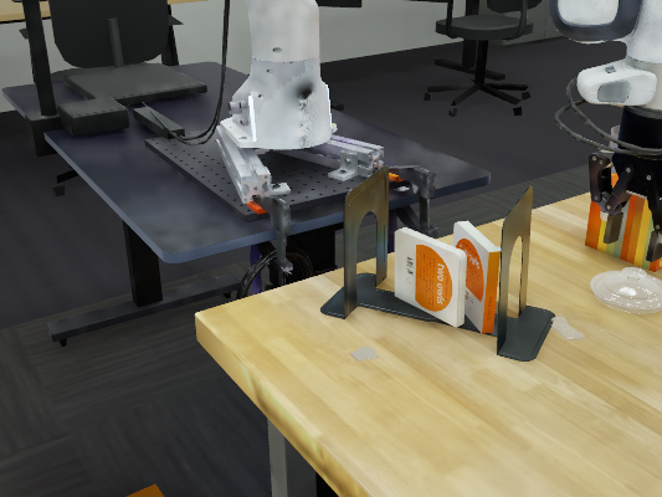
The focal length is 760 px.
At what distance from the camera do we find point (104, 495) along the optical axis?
1.66 meters

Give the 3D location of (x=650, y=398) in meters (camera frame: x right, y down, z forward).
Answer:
(0.308, 0.145, 0.743)

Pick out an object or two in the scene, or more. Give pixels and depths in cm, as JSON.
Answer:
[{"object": "small clear lid", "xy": [612, 285], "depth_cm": 91.3}, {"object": "white book", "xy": [424, 269], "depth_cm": 86.5}, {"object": "black bookend", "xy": [516, 332], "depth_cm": 84.9}]

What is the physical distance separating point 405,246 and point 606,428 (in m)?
0.29

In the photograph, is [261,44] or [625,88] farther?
[261,44]

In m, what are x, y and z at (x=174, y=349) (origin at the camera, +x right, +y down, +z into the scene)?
(-0.452, 0.292, 2.179)

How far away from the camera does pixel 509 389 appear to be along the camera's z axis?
2.485ft

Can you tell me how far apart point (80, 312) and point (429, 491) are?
195.4cm

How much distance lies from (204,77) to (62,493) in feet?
3.62

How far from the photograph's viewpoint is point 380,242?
932mm

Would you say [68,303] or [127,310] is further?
[68,303]

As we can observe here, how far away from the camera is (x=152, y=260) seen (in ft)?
7.31

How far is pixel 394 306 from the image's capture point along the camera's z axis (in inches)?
35.45

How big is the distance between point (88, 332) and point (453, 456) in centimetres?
180.8

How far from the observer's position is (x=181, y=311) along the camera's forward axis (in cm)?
237.8

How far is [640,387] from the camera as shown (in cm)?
75.9

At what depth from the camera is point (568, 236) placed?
1.08 meters

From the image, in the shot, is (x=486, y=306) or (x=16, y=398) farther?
(x=16, y=398)
